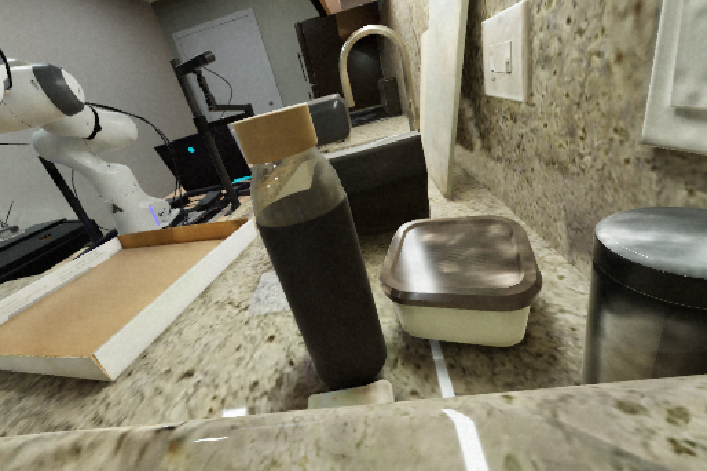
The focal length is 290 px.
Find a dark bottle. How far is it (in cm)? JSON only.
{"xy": [301, 189], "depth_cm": 18.2}
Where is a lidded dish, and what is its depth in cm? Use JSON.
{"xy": [417, 327], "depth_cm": 26.3}
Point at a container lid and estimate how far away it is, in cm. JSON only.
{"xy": [476, 265], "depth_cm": 25.5}
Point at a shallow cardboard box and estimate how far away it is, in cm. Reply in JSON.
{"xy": [15, 333], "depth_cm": 47.5}
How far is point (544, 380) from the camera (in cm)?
21.7
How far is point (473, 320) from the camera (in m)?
0.235
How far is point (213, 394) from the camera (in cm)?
27.8
